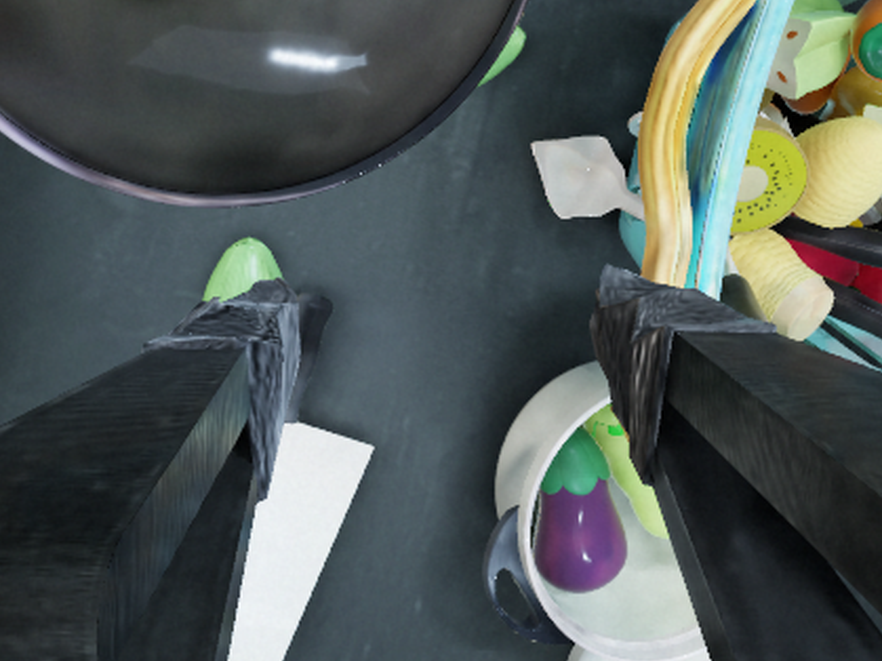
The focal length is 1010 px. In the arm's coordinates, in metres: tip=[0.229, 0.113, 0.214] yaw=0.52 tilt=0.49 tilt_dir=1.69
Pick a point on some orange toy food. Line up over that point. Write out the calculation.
Orange toy food: at (880, 47)
Where the gripper would land: (266, 173)
Error right in the picture ≈ 0.215 m
Error up in the picture ≈ 0.045 m
Picture right, in the arm's axes = (cos(yaw), sin(yaw)) = (cos(0.52), sin(0.52)) = (0.868, 0.497)
Picture up, in the arm's axes = (-sin(yaw), cos(yaw)) = (-0.497, 0.868)
Move = error right * picture right + error up * picture up = 0.215 * (0.868, 0.497) + 0.045 * (-0.497, 0.868) = (0.164, 0.146) m
Goal = tip + move = (0.229, 0.113) + (0.164, 0.146) = (0.393, 0.259) m
Distance to move = sqrt(0.164^2 + 0.146^2) = 0.220 m
Lined up before moving (within 0.02 m)? 0.220 >= 0.02, so no
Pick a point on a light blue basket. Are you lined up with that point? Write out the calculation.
Light blue basket: at (691, 175)
Where the gripper would land: (266, 173)
Error right in the picture ≈ 0.124 m
Error up in the picture ≈ 0.003 m
Picture right, in the arm's axes = (cos(yaw), sin(yaw)) = (cos(0.52), sin(0.52)) = (0.868, 0.497)
Picture up, in the arm's axes = (-sin(yaw), cos(yaw)) = (-0.497, 0.868)
Move = error right * picture right + error up * picture up = 0.124 * (0.868, 0.497) + 0.003 * (-0.497, 0.868) = (0.106, 0.064) m
Goal = tip + move = (0.229, 0.113) + (0.106, 0.064) = (0.335, 0.177) m
Distance to move = sqrt(0.106^2 + 0.064^2) = 0.124 m
Lined up (within 0.02 m)? 0.124 >= 0.02, so no
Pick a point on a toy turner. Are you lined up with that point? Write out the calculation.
Toy turner: at (571, 169)
Where the gripper would land: (266, 173)
Error right in the picture ≈ 0.130 m
Error up in the picture ≈ -0.002 m
Picture right, in the arm's axes = (cos(yaw), sin(yaw)) = (cos(0.52), sin(0.52)) = (0.868, 0.497)
Picture up, in the arm's axes = (-sin(yaw), cos(yaw)) = (-0.497, 0.868)
Move = error right * picture right + error up * picture up = 0.130 * (0.868, 0.497) + (-0.002) * (-0.497, 0.868) = (0.114, 0.063) m
Goal = tip + move = (0.229, 0.113) + (0.114, 0.063) = (0.343, 0.176) m
Distance to move = sqrt(0.114^2 + 0.063^2) = 0.130 m
Lined up (within 0.02 m)? 0.130 >= 0.02, so no
